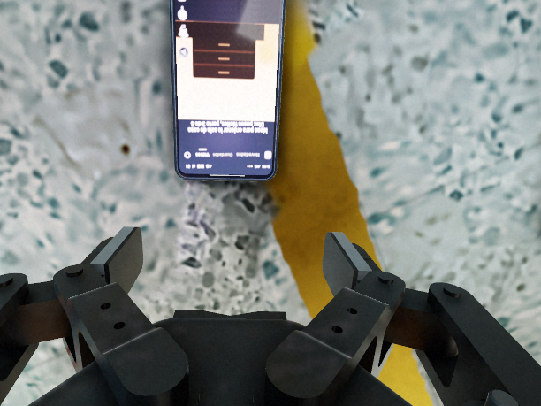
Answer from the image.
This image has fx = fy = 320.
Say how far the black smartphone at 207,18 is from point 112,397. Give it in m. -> ~0.214 m
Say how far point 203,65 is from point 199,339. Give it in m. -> ~0.186 m
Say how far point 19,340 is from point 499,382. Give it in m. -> ~0.126 m
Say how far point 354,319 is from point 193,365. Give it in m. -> ~0.039 m
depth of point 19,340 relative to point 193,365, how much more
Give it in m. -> ~0.022 m
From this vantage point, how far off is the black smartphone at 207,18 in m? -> ~0.202 m
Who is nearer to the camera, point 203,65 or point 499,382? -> Point 499,382
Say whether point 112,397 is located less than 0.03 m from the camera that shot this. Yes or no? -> No
